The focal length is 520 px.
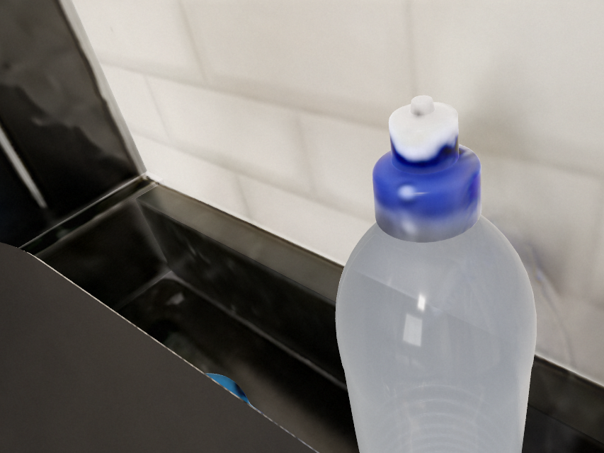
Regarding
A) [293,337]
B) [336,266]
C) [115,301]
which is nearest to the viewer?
[336,266]

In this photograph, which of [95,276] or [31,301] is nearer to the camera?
[31,301]

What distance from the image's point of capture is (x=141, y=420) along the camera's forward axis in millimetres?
98

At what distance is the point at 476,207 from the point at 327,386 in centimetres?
25.2

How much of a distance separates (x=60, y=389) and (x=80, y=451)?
0.048 ft

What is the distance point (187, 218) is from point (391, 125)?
0.955 feet

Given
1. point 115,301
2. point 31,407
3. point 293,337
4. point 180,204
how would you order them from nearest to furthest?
point 31,407 < point 293,337 < point 180,204 < point 115,301

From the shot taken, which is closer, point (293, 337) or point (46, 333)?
point (46, 333)

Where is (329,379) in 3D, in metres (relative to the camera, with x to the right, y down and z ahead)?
(0.019, 0.105, 0.360)

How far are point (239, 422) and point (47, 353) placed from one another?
41 mm

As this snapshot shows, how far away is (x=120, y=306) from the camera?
463mm

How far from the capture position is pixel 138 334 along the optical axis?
117 millimetres

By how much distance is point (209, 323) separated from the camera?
0.43 metres

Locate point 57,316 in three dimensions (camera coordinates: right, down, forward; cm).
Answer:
(-5.3, 2.0, 11.6)

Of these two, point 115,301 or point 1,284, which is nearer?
point 1,284

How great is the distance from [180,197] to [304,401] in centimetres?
18.7

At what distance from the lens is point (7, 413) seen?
93 millimetres

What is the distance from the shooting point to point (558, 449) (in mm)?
223

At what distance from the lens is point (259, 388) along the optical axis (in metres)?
0.37

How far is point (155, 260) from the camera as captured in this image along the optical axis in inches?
18.65

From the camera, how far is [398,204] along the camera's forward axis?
129 mm

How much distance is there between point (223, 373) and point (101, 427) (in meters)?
0.30

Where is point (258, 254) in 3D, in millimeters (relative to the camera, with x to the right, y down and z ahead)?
(-28, 18, 341)
